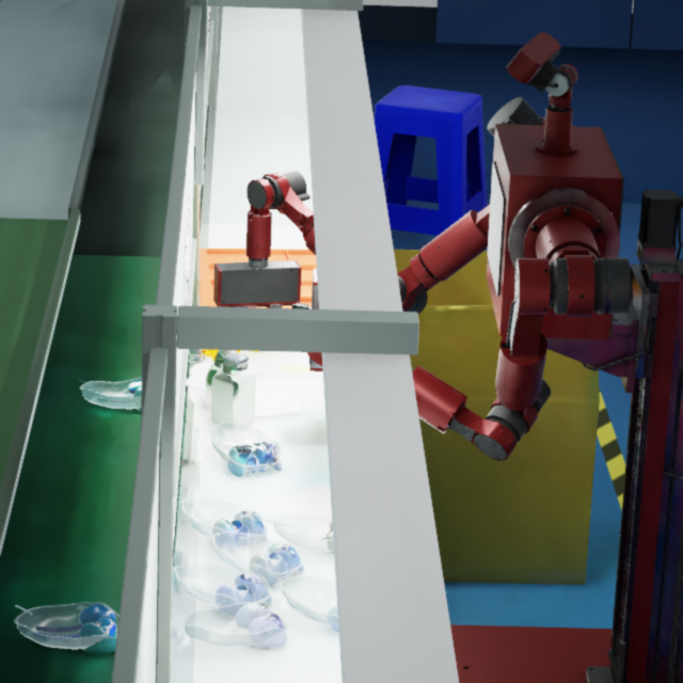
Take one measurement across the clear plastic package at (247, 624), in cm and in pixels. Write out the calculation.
Physical size ~ 16.0 cm
Opposite edges: (182, 623), (288, 625)
Size in the image = sqrt((288 - 182)**2 + (625 - 623)**2) = 106 px
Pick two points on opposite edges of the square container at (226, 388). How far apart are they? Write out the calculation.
Physical size ~ 7.7 cm
Opposite edges: (211, 388), (255, 388)
Size in the image = 255 - 211 = 44 px
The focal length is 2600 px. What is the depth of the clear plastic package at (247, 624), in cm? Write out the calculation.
Distance from the camera = focal length * physical size / size in the image = 2600 * 16.0 / 106 = 392.5 cm
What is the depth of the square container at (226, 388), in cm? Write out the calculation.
Distance from the camera = focal length * physical size / size in the image = 2600 * 7.7 / 44 = 455.0 cm
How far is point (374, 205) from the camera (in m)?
3.622
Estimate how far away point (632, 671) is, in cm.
449.2
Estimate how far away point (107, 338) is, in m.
5.025
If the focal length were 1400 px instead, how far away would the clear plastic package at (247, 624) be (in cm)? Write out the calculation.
Distance from the camera = focal length * physical size / size in the image = 1400 * 16.0 / 106 = 211.3 cm
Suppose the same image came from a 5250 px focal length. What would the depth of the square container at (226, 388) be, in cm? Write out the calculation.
Distance from the camera = focal length * physical size / size in the image = 5250 * 7.7 / 44 = 918.8 cm
